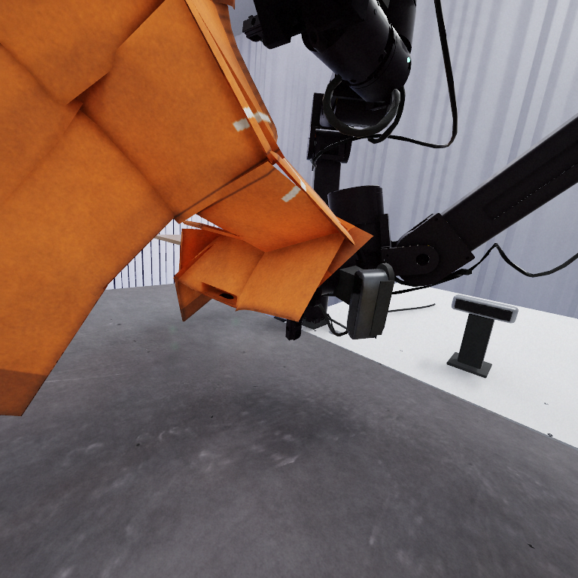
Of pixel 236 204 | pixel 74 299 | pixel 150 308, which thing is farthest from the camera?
pixel 150 308

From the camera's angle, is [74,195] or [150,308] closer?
[74,195]

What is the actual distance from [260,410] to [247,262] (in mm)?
184

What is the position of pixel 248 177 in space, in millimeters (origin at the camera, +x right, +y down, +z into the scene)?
(-24, -66, 175)

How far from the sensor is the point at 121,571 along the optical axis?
188 millimetres

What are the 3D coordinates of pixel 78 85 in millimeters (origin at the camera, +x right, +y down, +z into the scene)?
(-104, -101, 145)

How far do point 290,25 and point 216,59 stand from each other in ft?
0.44

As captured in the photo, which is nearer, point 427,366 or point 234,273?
point 234,273

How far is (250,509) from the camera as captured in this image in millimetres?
234

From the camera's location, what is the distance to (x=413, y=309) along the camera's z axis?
0.80 m

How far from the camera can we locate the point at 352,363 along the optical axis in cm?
48.8

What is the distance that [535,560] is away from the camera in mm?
216

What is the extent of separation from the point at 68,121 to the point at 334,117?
20.0 centimetres

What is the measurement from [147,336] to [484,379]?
0.57 meters

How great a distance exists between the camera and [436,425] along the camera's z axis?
353 millimetres

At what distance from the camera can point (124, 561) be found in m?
0.19

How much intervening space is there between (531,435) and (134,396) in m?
0.48

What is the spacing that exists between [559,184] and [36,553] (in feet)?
1.64

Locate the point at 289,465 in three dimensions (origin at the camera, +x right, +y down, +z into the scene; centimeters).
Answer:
(0.0, 16.7, 27.8)

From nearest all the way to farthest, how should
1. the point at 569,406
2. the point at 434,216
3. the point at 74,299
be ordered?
the point at 74,299 < the point at 434,216 < the point at 569,406

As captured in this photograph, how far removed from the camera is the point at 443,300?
916mm

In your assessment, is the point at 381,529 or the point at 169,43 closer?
the point at 169,43

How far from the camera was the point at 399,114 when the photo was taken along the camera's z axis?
1.159 ft
